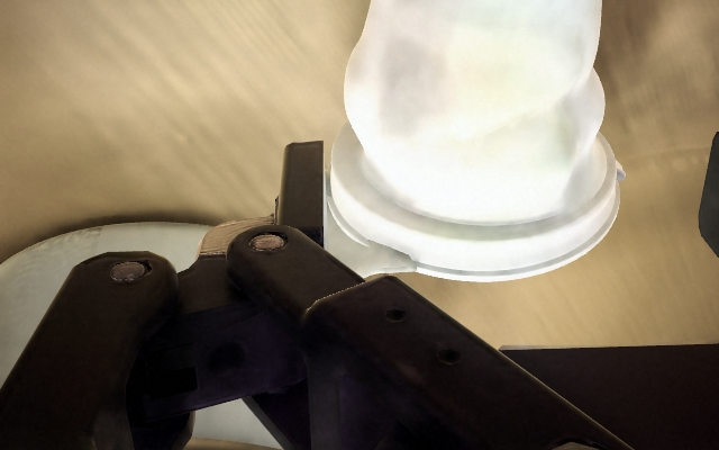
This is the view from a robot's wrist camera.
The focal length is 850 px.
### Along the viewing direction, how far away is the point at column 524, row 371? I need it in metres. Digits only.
0.083

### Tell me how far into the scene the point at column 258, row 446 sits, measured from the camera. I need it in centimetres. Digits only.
24.0

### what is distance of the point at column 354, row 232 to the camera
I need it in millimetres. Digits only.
203

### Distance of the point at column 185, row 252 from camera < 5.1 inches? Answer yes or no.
No.

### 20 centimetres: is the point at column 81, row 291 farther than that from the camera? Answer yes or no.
No.

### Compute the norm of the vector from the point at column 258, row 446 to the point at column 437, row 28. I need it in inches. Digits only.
5.2

